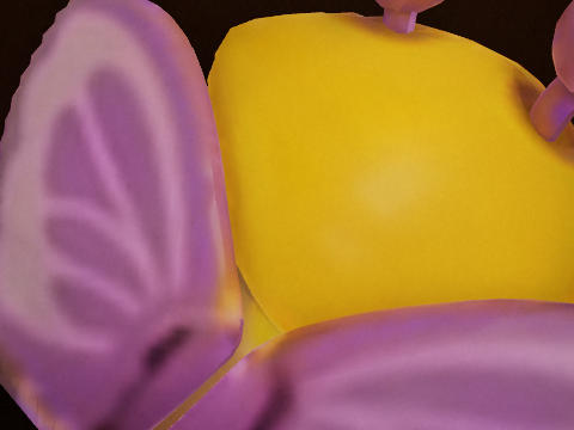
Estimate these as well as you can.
How far away from the viewer does the spot at x=141, y=418 sit in centimetres? No need to be exact. Number only.
6

From where this photo was taken, how far away is the spot at x=127, y=54 in centimetres? No need to be exact. Number only.
6

Please report the distance between the lens and the spot at x=63, y=197. Use centimetres. No need to be exact. Number only.
6

distance camera the spot at x=251, y=97
Use centimetres. No need to be exact. Number only.
6

